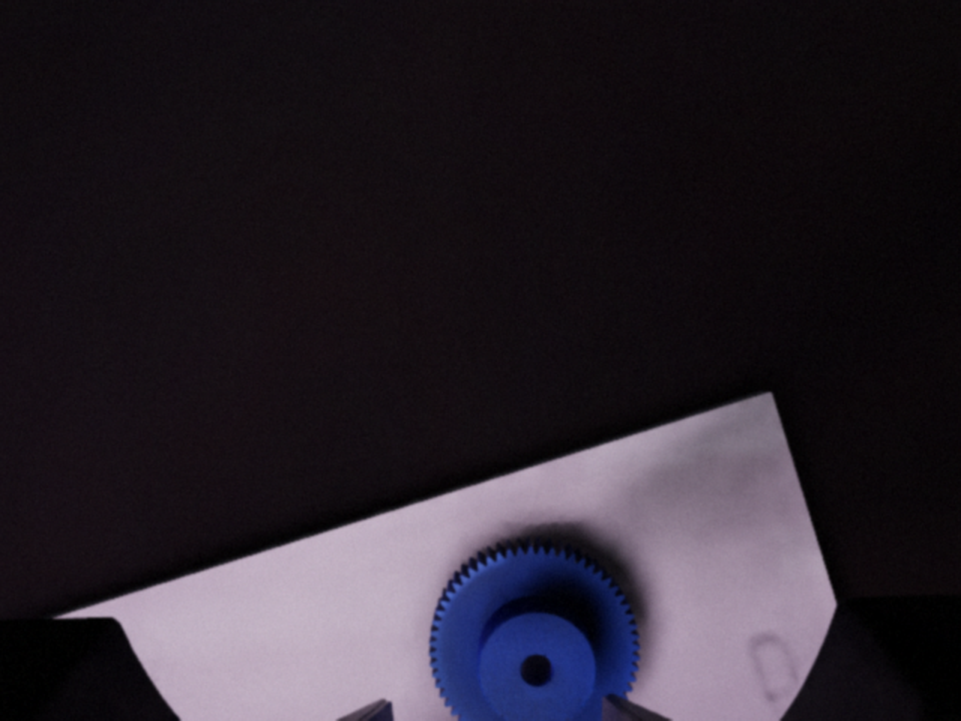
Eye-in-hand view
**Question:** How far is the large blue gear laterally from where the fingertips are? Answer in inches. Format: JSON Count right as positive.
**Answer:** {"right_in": 0.7}

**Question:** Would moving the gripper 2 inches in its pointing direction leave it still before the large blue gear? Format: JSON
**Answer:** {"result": false}

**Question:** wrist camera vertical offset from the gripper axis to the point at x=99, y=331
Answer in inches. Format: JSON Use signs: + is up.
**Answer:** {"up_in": 2.6}

